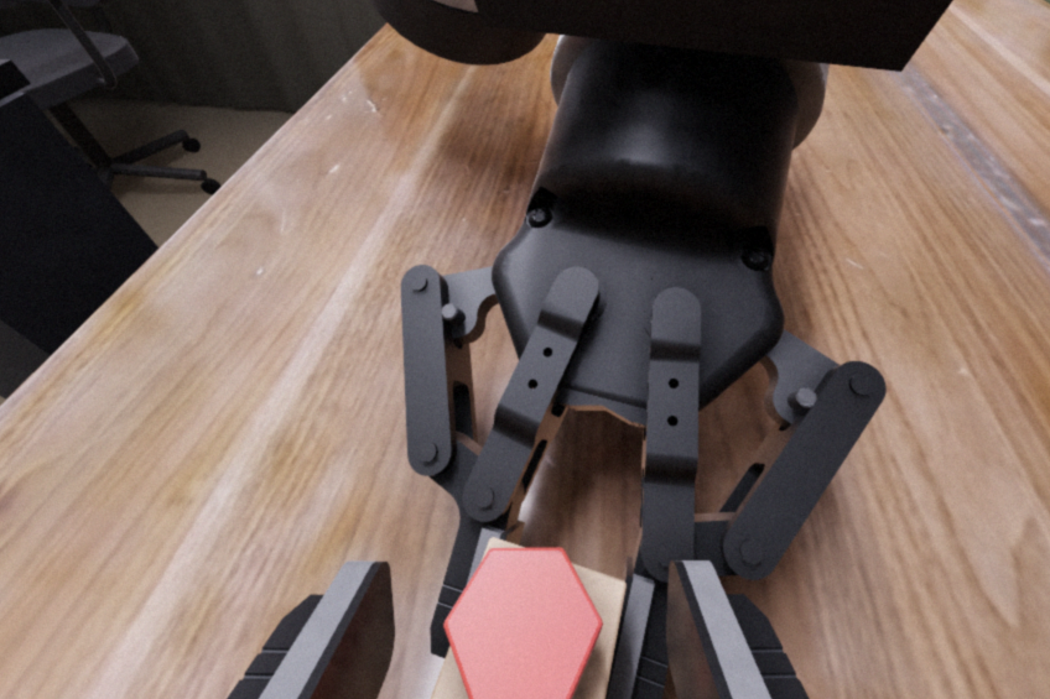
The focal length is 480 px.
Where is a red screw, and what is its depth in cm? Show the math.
Location: (544, 624)
Edges: (445, 632), (600, 632)
Size in the image = 600 - 445 = 155 px
Physical size ≈ 2.5 cm
Distance = focal length × physical size / size in the image = 480 × 2.5 / 155 = 7.7 cm
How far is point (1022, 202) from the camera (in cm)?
27.3
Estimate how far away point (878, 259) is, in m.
0.244
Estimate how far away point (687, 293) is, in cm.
12.2
